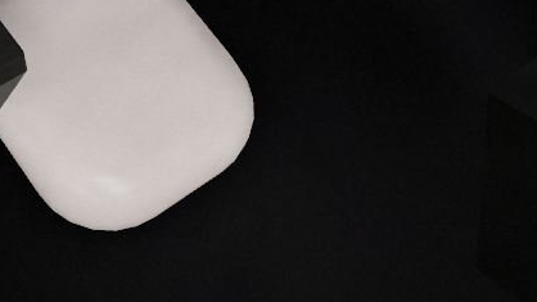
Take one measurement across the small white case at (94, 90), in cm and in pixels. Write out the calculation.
Physical size ≈ 5.0 cm
Opposite edges: (8, 149), (201, 19)
Size in the image = √((201 - 8)² + (149 - 19)²) = 233 px
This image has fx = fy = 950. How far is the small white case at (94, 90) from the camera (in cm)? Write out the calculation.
Depth = focal length × physical size / size in the image = 950 × 5.0 / 233 = 20.4 cm
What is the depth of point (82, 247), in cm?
20.0
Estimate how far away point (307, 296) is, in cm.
20.1
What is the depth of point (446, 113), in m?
0.225
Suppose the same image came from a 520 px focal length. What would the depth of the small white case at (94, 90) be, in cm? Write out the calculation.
Depth = focal length × physical size / size in the image = 520 × 5.0 / 233 = 11.2 cm
